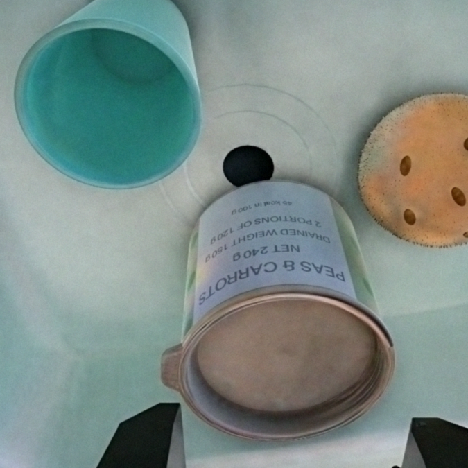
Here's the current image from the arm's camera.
Q1. Which way in the onboard image, up or down, gets the tool pointing at the teal cup?
A) down B) up
A1. B) up

Q2. For the next grasp on the brown spotted ball, shift left or shift right?
A) left B) right
A2. B) right

Q3. In the left-right direction, how far is the teal cup from the fingers?
A) right by 4.9 cm B) left by 4.9 cm
A3. B) left by 4.9 cm

Q4. What about the spot at pixel x=340, y=279, within 3 cm of the jaw tips?
A) No B) Yes
A4. A) No

Q5. Give the distance from the end effector fingertips to the spot at pixel x=363, y=56.
A) 7.2 cm B) 11.7 cm
A5. B) 11.7 cm

